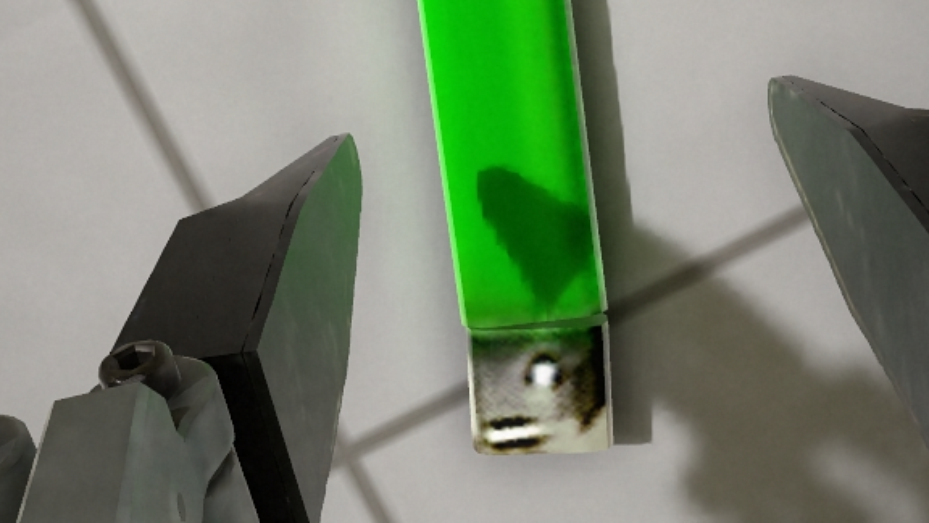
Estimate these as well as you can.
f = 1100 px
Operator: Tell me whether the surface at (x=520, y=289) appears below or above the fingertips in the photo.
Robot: The surface at (x=520, y=289) appears below the fingertips in the photo.
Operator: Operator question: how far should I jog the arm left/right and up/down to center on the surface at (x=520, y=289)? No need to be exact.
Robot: The horizontal and vertical correction to target the surface at (x=520, y=289) is 0 cm left and 3 cm down.
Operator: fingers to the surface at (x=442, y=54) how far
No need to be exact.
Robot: The distance separating the surface at (x=442, y=54) from the fingertips is 3 cm.
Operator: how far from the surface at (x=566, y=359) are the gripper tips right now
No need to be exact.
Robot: Distance from the claw tips to the surface at (x=566, y=359) is estimated at 4 cm.
